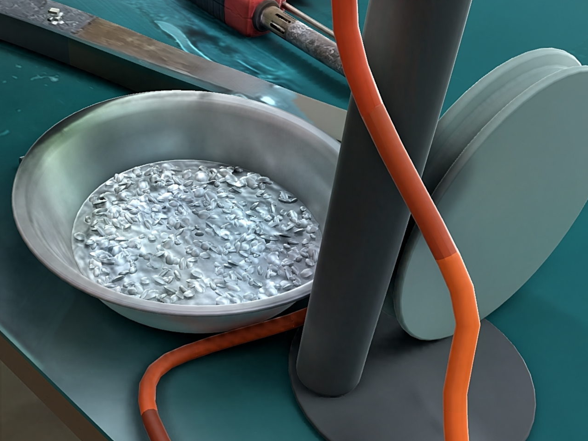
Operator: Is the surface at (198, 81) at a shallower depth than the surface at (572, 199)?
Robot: No
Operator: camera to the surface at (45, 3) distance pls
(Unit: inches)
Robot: 17.3 in
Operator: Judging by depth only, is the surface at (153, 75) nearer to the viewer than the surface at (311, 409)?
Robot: No
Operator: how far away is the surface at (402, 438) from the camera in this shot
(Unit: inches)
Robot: 10.2 in
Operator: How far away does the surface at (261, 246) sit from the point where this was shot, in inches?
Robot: 12.3 in
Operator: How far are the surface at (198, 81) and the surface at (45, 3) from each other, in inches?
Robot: 4.3 in
